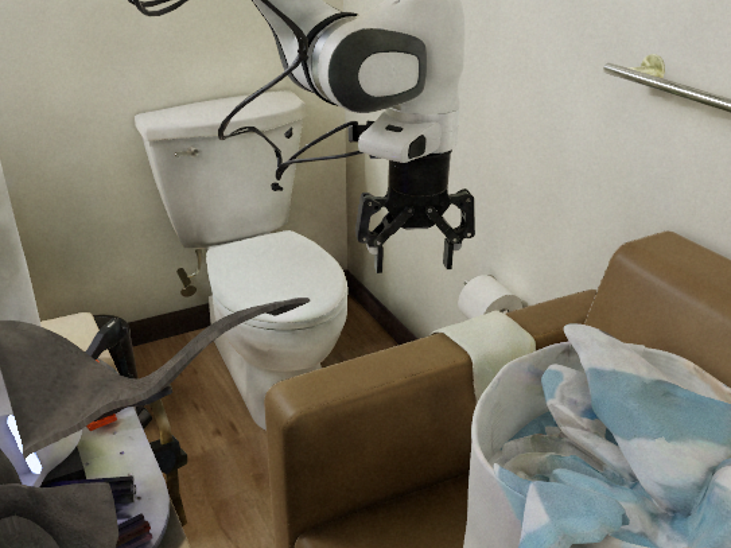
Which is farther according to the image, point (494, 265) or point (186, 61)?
point (186, 61)

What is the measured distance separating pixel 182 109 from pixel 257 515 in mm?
1174

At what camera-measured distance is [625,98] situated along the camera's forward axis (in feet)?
4.441

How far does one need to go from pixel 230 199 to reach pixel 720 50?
4.803 feet

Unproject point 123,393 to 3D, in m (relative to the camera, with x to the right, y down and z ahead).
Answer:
(-0.164, 0.081, 0.494)

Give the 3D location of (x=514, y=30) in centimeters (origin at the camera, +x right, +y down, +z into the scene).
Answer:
(32.2, -52.5, 158.8)

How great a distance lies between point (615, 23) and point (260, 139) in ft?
3.775

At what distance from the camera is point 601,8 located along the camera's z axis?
1.358m

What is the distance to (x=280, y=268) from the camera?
80.32 inches

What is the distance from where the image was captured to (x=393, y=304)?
2.455m

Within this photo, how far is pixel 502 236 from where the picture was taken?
1800mm

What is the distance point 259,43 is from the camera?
222.7cm

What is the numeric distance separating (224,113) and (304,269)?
21.21 inches

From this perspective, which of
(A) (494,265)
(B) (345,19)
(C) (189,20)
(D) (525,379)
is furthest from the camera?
(C) (189,20)

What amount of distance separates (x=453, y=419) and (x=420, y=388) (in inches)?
4.55

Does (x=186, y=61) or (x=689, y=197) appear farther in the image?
(x=186, y=61)

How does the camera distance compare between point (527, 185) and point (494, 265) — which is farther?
point (494, 265)

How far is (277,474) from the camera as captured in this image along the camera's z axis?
1196 mm

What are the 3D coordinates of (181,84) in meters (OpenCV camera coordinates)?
(-0.547, -0.563, 2.173)

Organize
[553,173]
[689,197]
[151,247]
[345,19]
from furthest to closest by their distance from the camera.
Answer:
[151,247]
[553,173]
[689,197]
[345,19]

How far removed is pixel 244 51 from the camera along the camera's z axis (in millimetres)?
2217

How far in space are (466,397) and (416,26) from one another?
0.691 m

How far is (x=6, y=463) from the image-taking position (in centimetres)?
64.5
